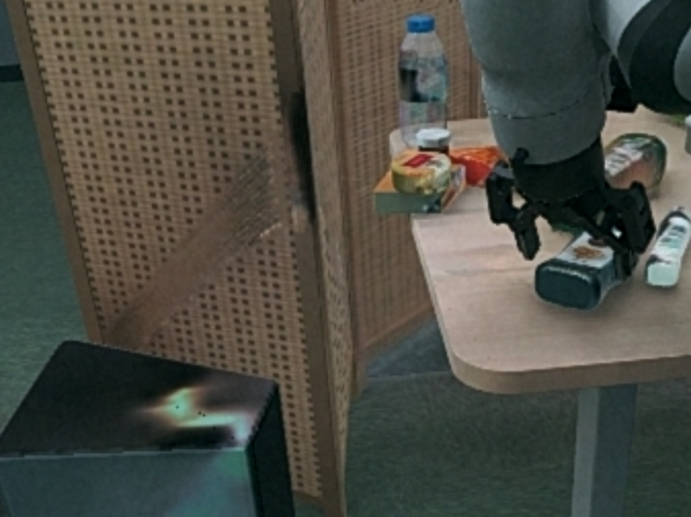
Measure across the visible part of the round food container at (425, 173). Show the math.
Physical size ≈ 6.7 cm
Endpoints: (391, 173), (451, 173)
Size in the image = 451 - 391 = 60 px
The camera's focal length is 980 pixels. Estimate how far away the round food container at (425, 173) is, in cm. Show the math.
Depth = focal length × physical size / size in the image = 980 × 6.7 / 60 = 109.4 cm
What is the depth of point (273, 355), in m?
1.642
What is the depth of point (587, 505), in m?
1.317
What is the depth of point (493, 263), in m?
1.004
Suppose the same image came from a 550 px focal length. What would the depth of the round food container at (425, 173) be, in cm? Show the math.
Depth = focal length × physical size / size in the image = 550 × 6.7 / 60 = 61.4 cm
